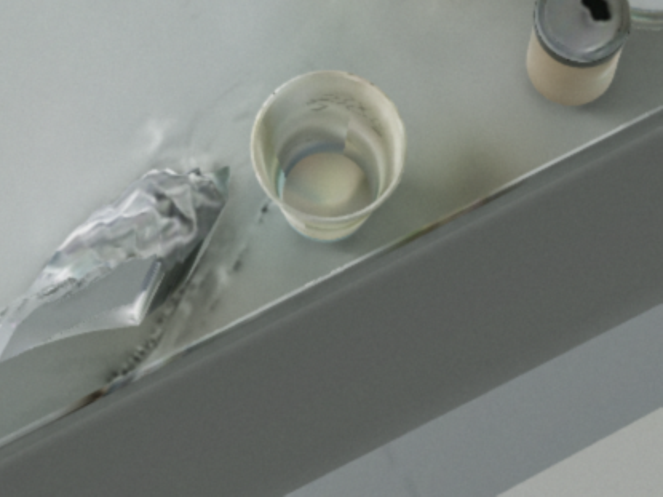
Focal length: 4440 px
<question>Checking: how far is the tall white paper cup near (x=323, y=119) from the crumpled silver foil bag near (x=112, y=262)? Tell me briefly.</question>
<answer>About 0.15 metres apart.</answer>
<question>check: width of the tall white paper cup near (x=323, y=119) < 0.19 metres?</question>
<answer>yes</answer>
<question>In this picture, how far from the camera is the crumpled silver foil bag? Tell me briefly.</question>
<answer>2.70 metres from the camera.</answer>
